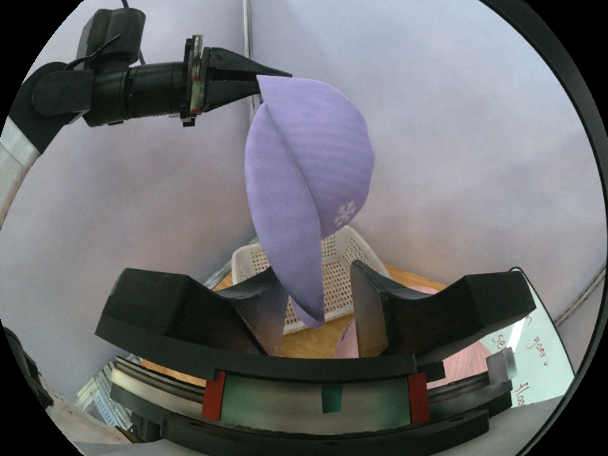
Looking at this photo, is the spot at pixel column 312, row 265 farther from the camera than the spot at pixel column 401, row 346? -> yes
Measure the spot at pixel column 110, row 365 to the purple hat at column 294, row 179, straight line. Round it. Use a full sentence. -> Between the spot at pixel column 110, row 365 and the purple hat at column 294, row 179, the distance is 70 centimetres.
is the purple hat at column 294, row 179 further away than 21 centimetres from cam -> no
Identify whichever of the spot at pixel column 345, row 189 and the spot at pixel column 324, row 356 lies farther from the camera. Use a full sentence. -> Between the spot at pixel column 324, row 356 and the spot at pixel column 345, row 189, the one that lies farther from the camera is the spot at pixel column 324, row 356.
How far back from the lens is the spot at pixel column 110, row 365? Round it. Use a full sentence. -> The range from the camera to the spot at pixel column 110, row 365 is 34 centimetres.
